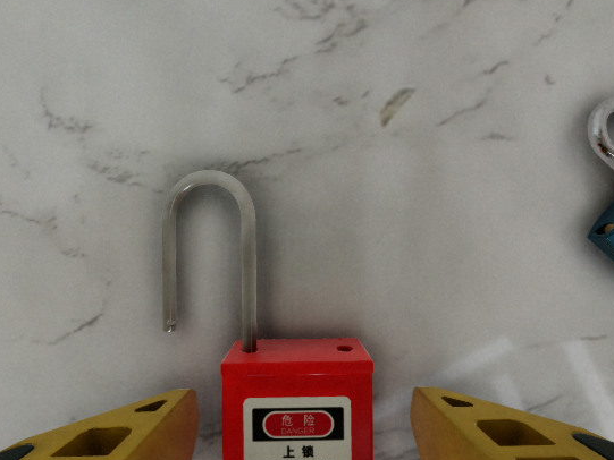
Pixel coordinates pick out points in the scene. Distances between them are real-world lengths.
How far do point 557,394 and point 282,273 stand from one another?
9.6cm

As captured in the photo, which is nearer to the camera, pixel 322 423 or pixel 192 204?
pixel 322 423

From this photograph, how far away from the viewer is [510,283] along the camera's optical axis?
0.100 meters

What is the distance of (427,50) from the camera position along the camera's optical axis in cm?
10.2

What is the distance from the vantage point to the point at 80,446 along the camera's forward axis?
62 millimetres

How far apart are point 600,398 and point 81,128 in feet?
0.605

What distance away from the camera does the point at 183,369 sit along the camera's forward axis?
0.316 ft

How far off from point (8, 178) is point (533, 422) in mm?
154

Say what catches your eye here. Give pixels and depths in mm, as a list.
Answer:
- red padlock (272,397): 76 mm

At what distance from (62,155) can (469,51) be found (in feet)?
0.426

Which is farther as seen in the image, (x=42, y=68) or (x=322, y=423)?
(x=42, y=68)

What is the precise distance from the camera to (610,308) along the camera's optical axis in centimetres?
10.1

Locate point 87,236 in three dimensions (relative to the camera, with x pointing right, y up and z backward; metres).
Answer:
(-0.068, -0.002, -0.097)

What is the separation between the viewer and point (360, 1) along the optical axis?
102 mm

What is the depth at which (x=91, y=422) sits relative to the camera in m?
0.066

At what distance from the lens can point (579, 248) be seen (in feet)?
0.332

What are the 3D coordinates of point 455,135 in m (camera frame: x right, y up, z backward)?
(0.046, 0.029, -0.101)
